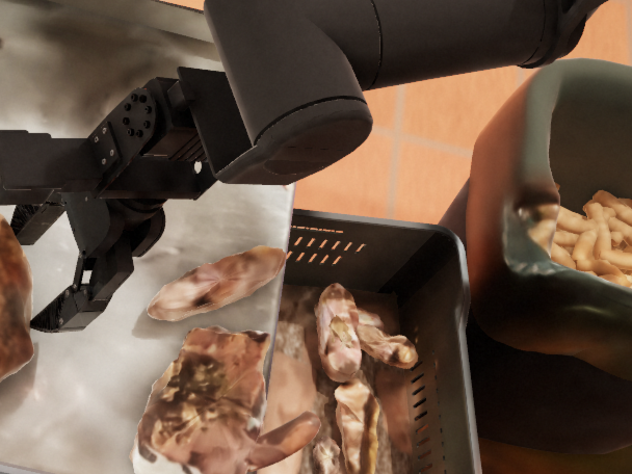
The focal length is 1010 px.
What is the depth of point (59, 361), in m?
0.85
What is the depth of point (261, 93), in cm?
60.4
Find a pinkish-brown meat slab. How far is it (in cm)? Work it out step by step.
Pixel: (193, 414)
Edges: (133, 467), (263, 377)
Apparent size = √((263 − 133)² + (467 − 377)²) = 158 px
Real size ≈ 13.3 cm
Depth = focal length × real size ÷ apparent size = 1010 × 13.3 ÷ 158 = 85.0 cm
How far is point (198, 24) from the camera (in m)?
1.02
